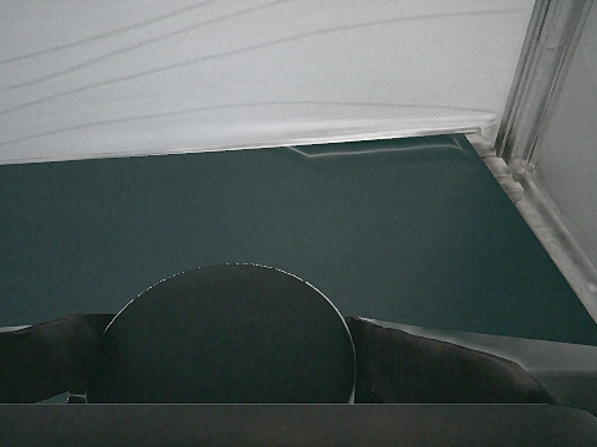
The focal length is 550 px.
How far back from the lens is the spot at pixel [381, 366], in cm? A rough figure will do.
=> around 7 cm
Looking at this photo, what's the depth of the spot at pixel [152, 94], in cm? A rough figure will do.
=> around 40 cm
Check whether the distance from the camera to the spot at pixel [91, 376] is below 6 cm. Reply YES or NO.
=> NO
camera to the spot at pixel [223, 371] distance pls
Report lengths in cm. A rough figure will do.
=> around 8 cm
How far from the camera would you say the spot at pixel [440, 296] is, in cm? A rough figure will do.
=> around 31 cm
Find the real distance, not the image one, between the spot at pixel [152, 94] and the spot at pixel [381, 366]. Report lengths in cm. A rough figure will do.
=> around 37 cm
